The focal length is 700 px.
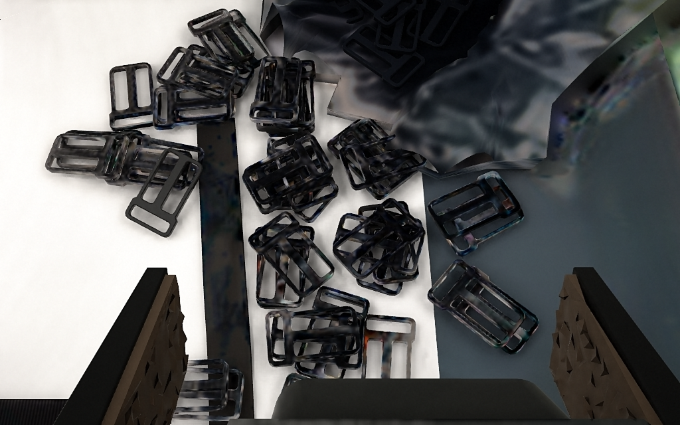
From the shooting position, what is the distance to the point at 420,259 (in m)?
0.292

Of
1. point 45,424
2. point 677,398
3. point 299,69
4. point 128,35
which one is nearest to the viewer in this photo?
point 677,398

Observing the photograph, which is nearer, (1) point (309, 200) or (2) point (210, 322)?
(2) point (210, 322)

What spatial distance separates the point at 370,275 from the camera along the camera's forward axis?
28.8 centimetres

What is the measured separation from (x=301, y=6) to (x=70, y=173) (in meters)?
0.125

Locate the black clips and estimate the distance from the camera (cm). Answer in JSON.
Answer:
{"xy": [309, 76], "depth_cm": 32.1}

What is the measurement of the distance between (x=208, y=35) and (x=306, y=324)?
0.500 ft

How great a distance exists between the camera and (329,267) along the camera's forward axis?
11.16 inches

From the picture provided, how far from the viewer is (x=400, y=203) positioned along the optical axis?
29.7 centimetres

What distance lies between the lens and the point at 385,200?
0.959ft

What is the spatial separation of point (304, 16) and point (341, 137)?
56mm

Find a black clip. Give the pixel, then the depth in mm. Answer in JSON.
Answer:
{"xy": [123, 175], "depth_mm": 299}

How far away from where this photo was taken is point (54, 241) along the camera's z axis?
0.294m

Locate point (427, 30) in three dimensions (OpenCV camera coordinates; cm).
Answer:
(4.0, -8.3, 32.3)

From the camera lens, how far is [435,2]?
333 millimetres

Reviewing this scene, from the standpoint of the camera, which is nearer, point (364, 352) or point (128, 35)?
point (364, 352)

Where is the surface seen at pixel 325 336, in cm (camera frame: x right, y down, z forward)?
(-0.6, 4.7, 26.6)

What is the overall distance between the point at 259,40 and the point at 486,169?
12.5 centimetres

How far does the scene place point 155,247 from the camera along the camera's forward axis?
293 mm

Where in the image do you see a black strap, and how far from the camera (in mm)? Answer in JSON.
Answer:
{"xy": [213, 139], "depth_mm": 314}
